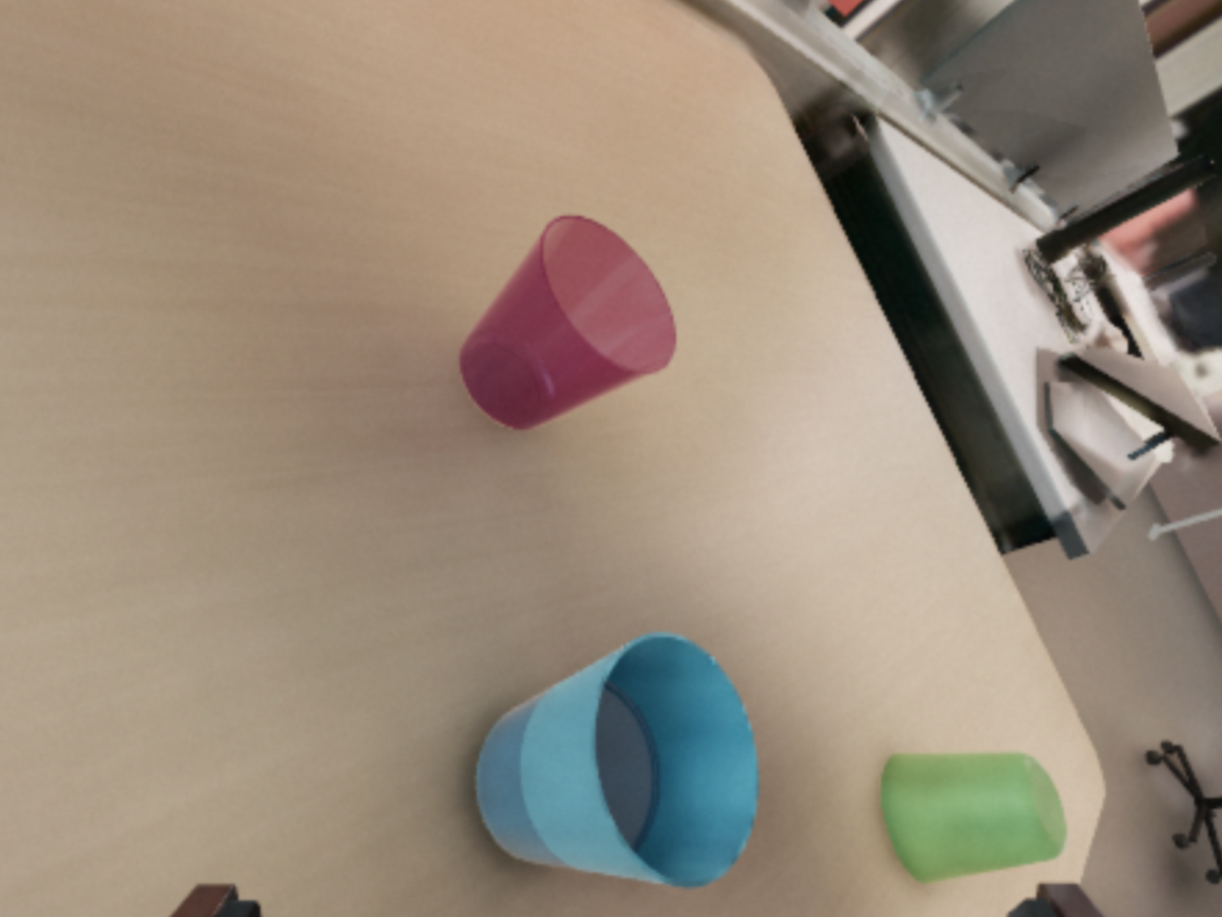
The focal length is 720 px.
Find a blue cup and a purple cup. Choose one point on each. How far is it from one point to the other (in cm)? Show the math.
Blue cup: at (633, 727), depth ≈ 28.0 cm
Purple cup: at (527, 358), depth ≈ 30.0 cm
Difference across the image ≈ 15.3 cm
Depth difference = 30.0 - 28.0 = 2.0 cm
Straight-line distance = √(difference across the image² + depth difference²) = √(15.3² + 2.0²) = 15.4 cm
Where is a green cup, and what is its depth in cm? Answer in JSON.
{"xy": [929, 799], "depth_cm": 42.8}
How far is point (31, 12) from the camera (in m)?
0.27
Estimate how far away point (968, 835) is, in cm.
41.1
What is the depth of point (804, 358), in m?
0.63
